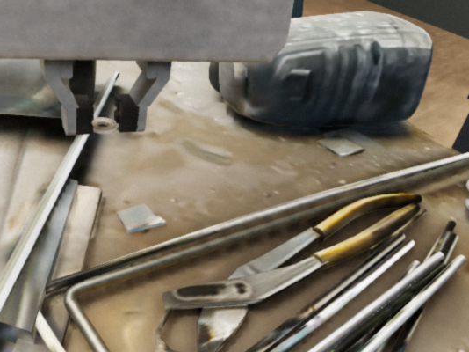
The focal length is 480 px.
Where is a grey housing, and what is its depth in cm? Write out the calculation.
Position in the image: (369, 46)
Endpoints: (209, 73), (430, 66)
Size in the image = √((430 - 209)² + (73 - 66)²) = 221 px
Physical size ≈ 19.9 cm
Depth = focal length × physical size / size in the image = 480 × 19.9 / 221 = 43.2 cm
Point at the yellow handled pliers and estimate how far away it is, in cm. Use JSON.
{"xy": [230, 309], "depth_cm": 27.4}
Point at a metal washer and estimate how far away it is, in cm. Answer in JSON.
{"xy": [97, 121], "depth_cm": 28.4}
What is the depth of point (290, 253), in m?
0.313
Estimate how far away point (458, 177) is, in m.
0.422
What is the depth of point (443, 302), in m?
0.305
